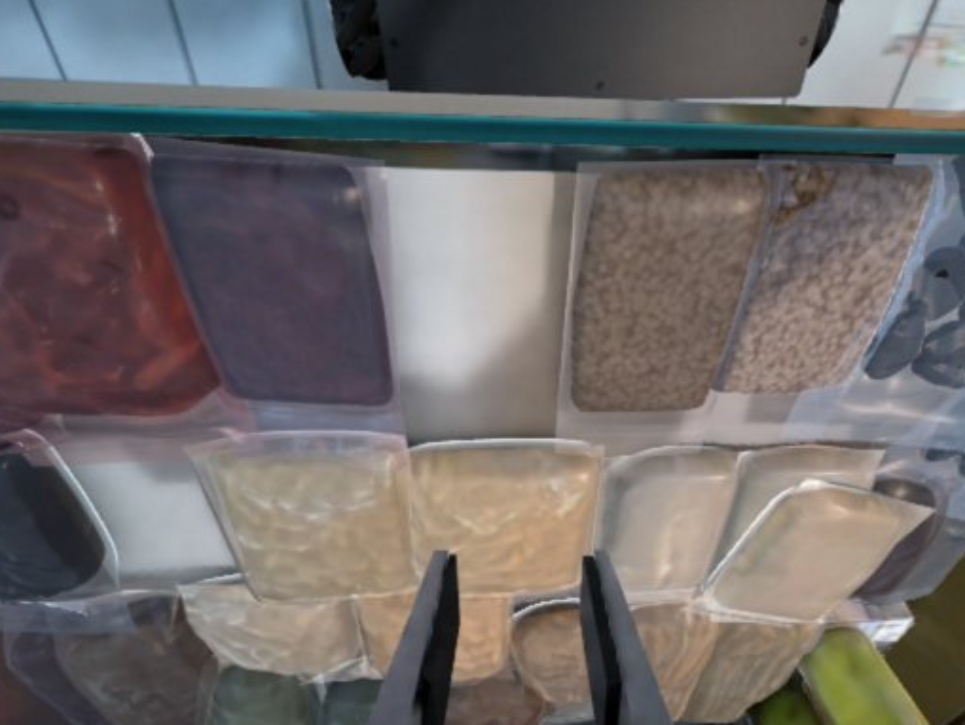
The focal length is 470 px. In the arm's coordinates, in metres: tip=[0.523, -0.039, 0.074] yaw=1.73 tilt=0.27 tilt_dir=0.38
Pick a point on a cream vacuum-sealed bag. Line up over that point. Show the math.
Cream vacuum-sealed bag: pixel (802, 547)
Where the gripper would land: (505, 354)
Offset right in the picture ≈ 0.164 m
Offset up in the picture ≈ -0.095 m
Picture right, in the arm's axes = (cos(yaw), sin(yaw)) = (cos(1.73), sin(1.73)) = (-0.159, 0.987)
Picture up, in the arm's axes = (-sin(yaw), cos(yaw)) = (-0.987, -0.159)
Move = offset right · picture right + offset up · picture up = 0.164 · (-0.159, 0.987) + (-0.095) · (-0.987, -0.159) = (0.068, 0.177) m
New position = tip + move = (0.523, -0.039) + (0.068, 0.177) = (0.591, 0.138) m
Length of the move = √(0.068² + 0.177²) = 0.190 m
Already lined up (within 0.02 m)? 0.190 ≥ 0.02, so no
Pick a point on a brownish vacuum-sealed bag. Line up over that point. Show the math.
Brownish vacuum-sealed bag: pixel (165, 663)
Where the gripper would land: (505, 354)
Offset right in the picture ≈ -0.238 m
Offset up in the picture ≈ -0.211 m
Picture right, in the arm's axes = (cos(yaw), sin(yaw)) = (cos(1.73), sin(1.73)) = (-0.159, 0.987)
Picture up, in the arm's axes = (-sin(yaw), cos(yaw)) = (-0.987, -0.159)
Move = offset right · picture right + offset up · picture up = -0.238 · (-0.159, 0.987) + (-0.211) · (-0.987, -0.159) = (0.246, -0.201) m
New position = tip + move = (0.523, -0.039) + (0.246, -0.201) = (0.769, -0.240) m
Length of the move = √(0.246² + (-0.201)²) = 0.318 m
Already lined up (within 0.02 m)? 0.318 ≥ 0.02, so no
